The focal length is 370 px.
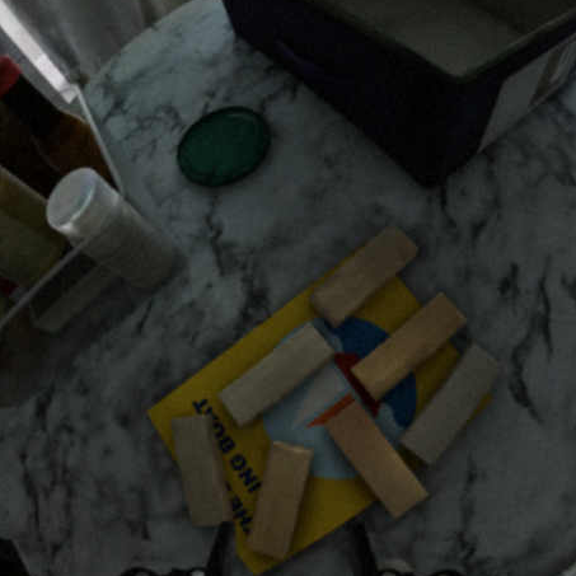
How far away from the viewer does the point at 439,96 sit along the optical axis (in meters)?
0.17

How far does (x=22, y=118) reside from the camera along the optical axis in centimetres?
17.6

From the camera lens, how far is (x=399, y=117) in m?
0.22

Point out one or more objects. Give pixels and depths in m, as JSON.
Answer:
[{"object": "green round lid", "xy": [244, 137], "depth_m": 0.303}, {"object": "clear plastic bin", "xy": [54, 327], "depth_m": 0.222}]

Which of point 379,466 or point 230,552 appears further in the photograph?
point 379,466

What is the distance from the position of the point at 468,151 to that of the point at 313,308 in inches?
6.55

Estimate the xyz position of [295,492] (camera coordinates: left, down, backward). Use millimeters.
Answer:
(-4, 123, -201)

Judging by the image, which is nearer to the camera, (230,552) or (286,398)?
(230,552)

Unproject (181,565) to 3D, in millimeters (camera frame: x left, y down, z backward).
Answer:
(41, 105, -110)

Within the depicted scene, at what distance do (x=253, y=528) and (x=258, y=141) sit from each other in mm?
292

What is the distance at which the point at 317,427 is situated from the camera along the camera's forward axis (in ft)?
0.73

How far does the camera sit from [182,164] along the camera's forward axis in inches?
12.17

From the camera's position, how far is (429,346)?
211 millimetres

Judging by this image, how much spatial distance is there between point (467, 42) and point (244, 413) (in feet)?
1.33

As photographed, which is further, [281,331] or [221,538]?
[281,331]

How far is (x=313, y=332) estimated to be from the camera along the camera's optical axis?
22.7 centimetres

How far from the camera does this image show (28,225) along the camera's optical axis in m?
0.23

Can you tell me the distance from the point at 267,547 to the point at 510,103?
346mm
